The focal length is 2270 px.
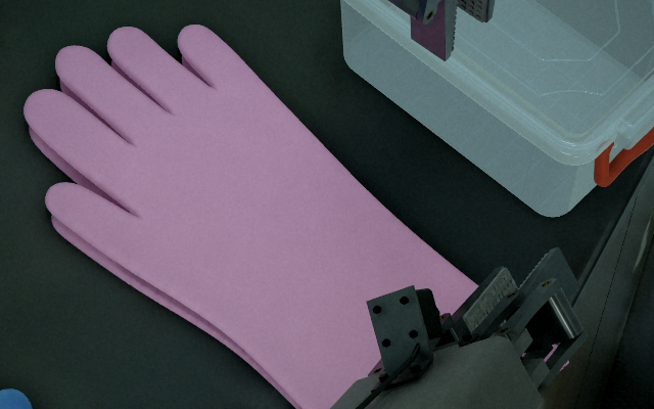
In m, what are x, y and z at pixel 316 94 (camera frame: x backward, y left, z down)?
(-1.313, 0.006, -0.064)

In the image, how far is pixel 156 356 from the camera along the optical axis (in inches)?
47.95

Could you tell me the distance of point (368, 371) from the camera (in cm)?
120.8

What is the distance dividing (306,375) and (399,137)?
169mm

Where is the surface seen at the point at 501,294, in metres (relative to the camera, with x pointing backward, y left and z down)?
(-1.145, -0.088, 0.046)

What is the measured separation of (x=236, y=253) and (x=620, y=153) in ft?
0.711

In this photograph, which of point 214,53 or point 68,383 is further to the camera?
point 214,53

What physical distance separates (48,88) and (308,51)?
0.500 feet

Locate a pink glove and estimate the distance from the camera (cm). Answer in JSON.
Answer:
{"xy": [244, 233], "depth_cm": 124.5}

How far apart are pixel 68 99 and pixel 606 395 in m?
0.746

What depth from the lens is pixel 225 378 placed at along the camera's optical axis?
1.212 metres

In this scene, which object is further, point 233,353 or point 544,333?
point 233,353

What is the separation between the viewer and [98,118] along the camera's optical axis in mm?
1290

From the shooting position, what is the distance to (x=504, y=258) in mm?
1260

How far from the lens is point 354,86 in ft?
4.322

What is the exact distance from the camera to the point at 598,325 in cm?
157.7

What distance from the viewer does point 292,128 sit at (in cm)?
128.2

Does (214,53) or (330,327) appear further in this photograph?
(214,53)
